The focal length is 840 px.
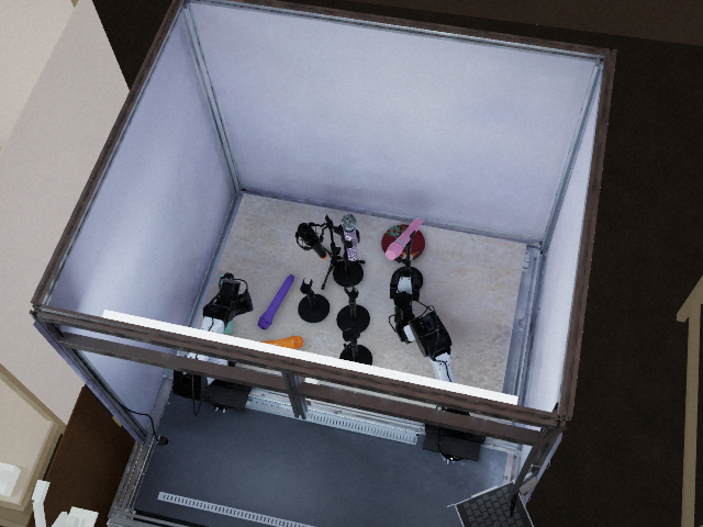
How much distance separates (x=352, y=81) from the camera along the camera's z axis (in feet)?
8.624

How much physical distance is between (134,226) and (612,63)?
141.8cm

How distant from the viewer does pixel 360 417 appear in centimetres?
283.6

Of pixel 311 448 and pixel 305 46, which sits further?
pixel 311 448

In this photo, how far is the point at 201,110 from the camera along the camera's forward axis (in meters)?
2.820

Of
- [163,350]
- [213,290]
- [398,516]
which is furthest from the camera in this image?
[213,290]

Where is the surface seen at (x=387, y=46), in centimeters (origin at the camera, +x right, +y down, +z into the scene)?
(10.4, -63.2, 245.9)

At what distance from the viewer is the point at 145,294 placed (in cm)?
264.1

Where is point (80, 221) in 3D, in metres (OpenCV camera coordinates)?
(-0.674, -0.105, 2.102)

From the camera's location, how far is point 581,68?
7.723 feet

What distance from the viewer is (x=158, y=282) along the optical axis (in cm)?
273.0

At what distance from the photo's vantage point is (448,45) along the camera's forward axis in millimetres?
2398

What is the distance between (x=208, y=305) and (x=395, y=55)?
0.968 meters

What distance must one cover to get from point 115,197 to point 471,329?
132.1cm

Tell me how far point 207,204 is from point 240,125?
1.021ft

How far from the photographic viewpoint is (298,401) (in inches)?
81.20

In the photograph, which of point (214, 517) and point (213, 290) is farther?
point (213, 290)
